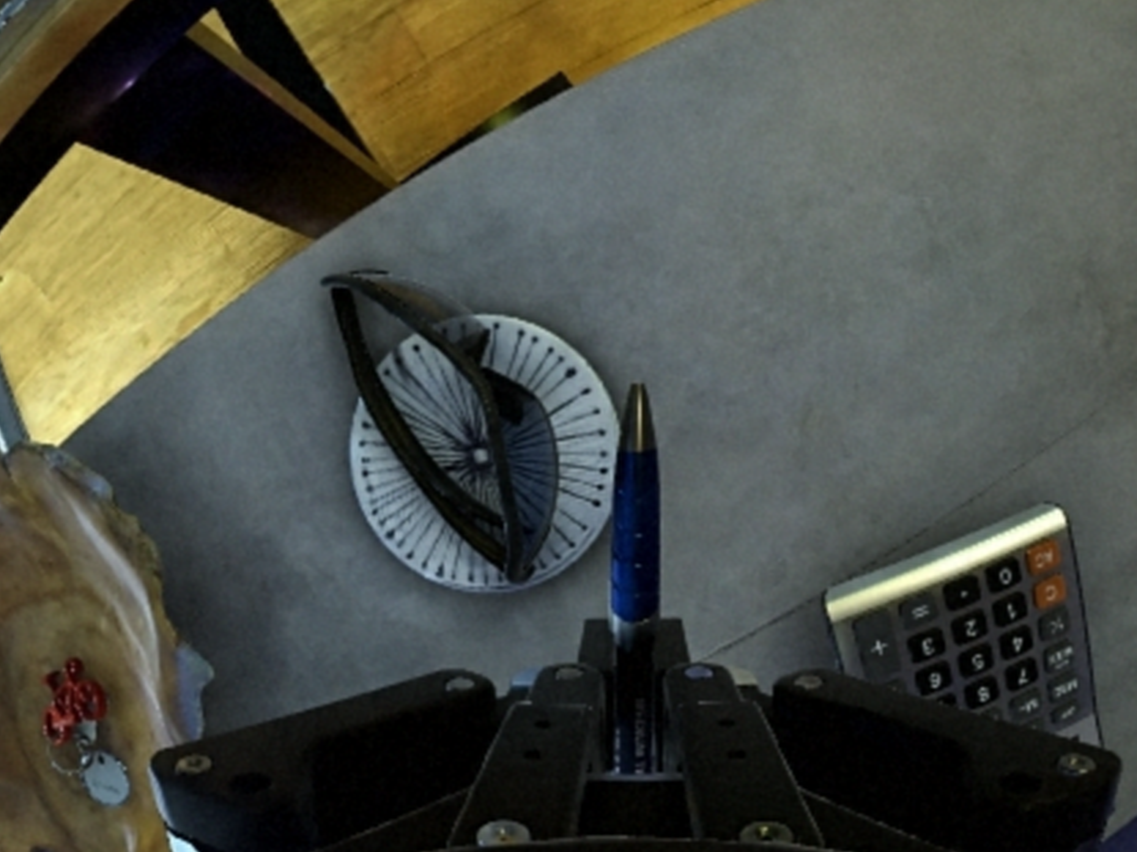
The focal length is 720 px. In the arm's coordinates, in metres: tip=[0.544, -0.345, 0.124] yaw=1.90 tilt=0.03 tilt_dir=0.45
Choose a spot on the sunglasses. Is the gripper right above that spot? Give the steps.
Sunglasses: at (502, 395)
Where the gripper would land: (632, 553)
Error right in the picture ~ -0.043 m
Error up in the picture ~ 0.060 m
Picture right, in the arm's axes = (cos(yaw), sin(yaw)) = (cos(1.90), sin(1.90)) = (-0.323, 0.946)
Picture up, in the arm's axes = (-sin(yaw), cos(yaw)) = (-0.946, -0.323)
Move = error right * picture right + error up * picture up = -0.043 * (-0.323, 0.946) + 0.060 * (-0.946, -0.323) = (-0.043, -0.060) m
New position = tip + move = (0.544, -0.345) + (-0.043, -0.060) = (0.501, -0.405) m
Length of the move = sqrt((-0.043)**2 + (-0.060)**2) = 0.074 m
Lined up (within 0.02 m)? 0.074 >= 0.02, so no
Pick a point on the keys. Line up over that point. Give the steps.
Keys: at (75, 705)
Where the gripper would land: (632, 553)
Error right in the picture ~ -0.267 m
Error up in the picture ~ -0.086 m
Picture right, in the arm's axes = (cos(yaw), sin(yaw)) = (cos(1.90), sin(1.90)) = (-0.323, 0.946)
Picture up, in the arm's axes = (-sin(yaw), cos(yaw)) = (-0.946, -0.323)
Move = error right * picture right + error up * picture up = -0.267 * (-0.323, 0.946) + (-0.086) * (-0.946, -0.323) = (0.168, -0.225) m
New position = tip + move = (0.544, -0.345) + (0.168, -0.225) = (0.712, -0.570) m
Length of the move = sqrt(0.168**2 + (-0.225)**2) = 0.281 m
Lined up to begin with (within 0.02 m)? 0.281 >= 0.02, so no
